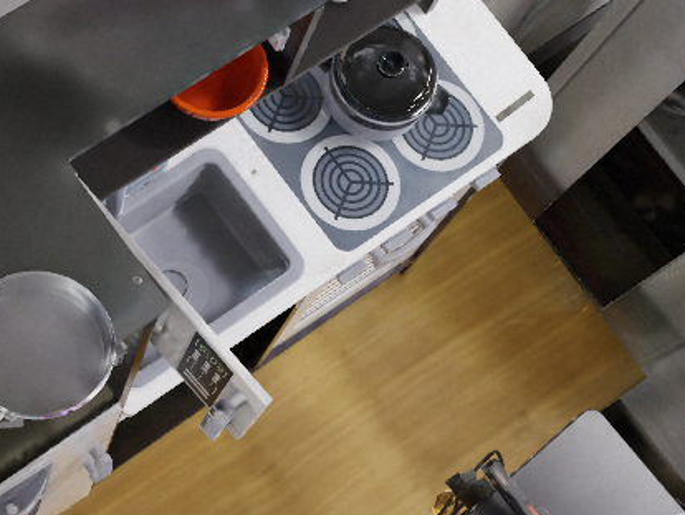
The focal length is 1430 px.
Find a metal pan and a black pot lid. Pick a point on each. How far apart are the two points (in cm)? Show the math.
Metal pan: at (10, 353), depth ≈ 113.9 cm
Black pot lid: at (389, 78), depth ≈ 160.1 cm
Difference across the image ≈ 46.3 cm
Depth difference = 160.1 − 113.9 = 46.2 cm
Total distance = √(difference across the image² + depth difference²) = √(46.3² + 46.2²) = 65.4 cm
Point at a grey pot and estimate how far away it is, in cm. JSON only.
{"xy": [340, 110], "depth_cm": 162.3}
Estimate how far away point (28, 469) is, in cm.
143.3
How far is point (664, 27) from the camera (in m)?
1.912
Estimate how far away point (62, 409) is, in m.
1.133
